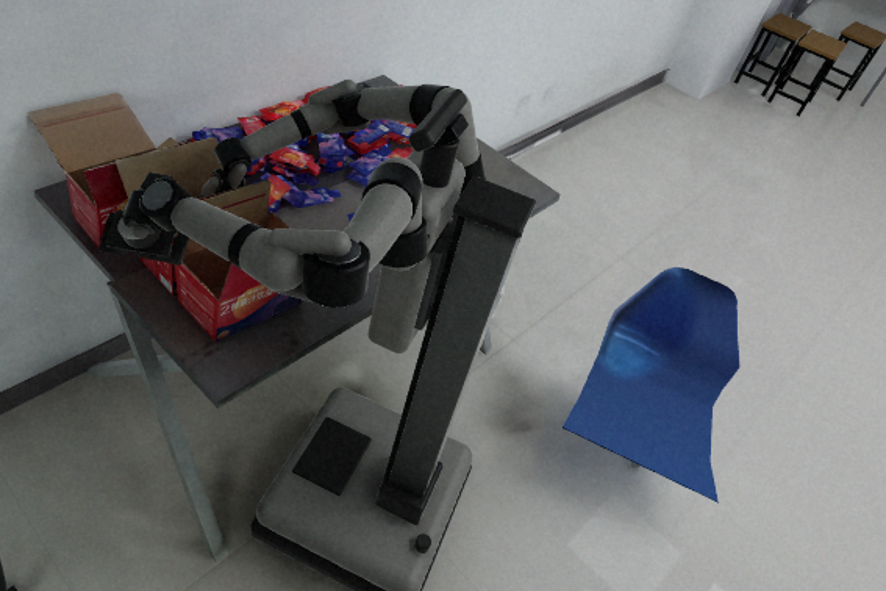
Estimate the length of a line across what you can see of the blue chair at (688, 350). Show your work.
Actual span ≈ 63.1 cm
Opposite edges: (640, 465), (718, 282)
Span in the image = √((718 − 640)² + (465 − 282)²) = 199 px
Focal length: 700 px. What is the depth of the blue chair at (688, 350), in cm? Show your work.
Depth = focal length × actual span ÷ span in the image = 700 × 63.1 ÷ 199 = 222.0 cm
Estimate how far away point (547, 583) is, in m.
2.01
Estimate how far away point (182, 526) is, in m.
1.95
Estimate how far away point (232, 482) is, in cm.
206.6
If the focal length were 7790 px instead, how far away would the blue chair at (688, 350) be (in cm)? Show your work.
Depth = focal length × actual span ÷ span in the image = 7790 × 63.1 ÷ 199 = 2470.1 cm
